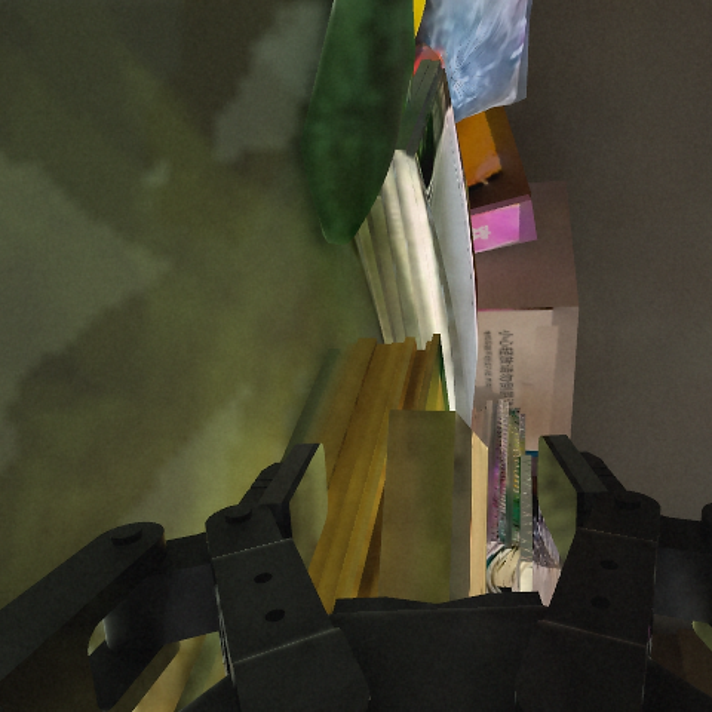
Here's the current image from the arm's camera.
Q1. Please report the distance between the fingertips and the point at 177,162. Answer in inches. No need to be exact. Reply in plain English.
A1. The gap from the gripper tips to the point at 177,162 is around 4 inches.

Q2. In the gripper frame, how far must I translate up or down so I'm aligned with the point at 378,49 (inches)? No need to be exact. Reply in plain English.
A2. In the eye-in-hand camera, the up/down gap between the gripper's aim and the point at 378,49 is 6 inches up.

Q3. Is the gripper going to be short of the point at 322,281 even after moving 8 inches in the direction it points?
A3. no

Q4. how much further does the gripper need to advance to be level with the point at 378,49
Answer in inches. No need to be exact. Reply in plain English.
A4. The forward offset of the point at 378,49 from the gripper's fingertips along the gripper's pointing direction is 6 inches.

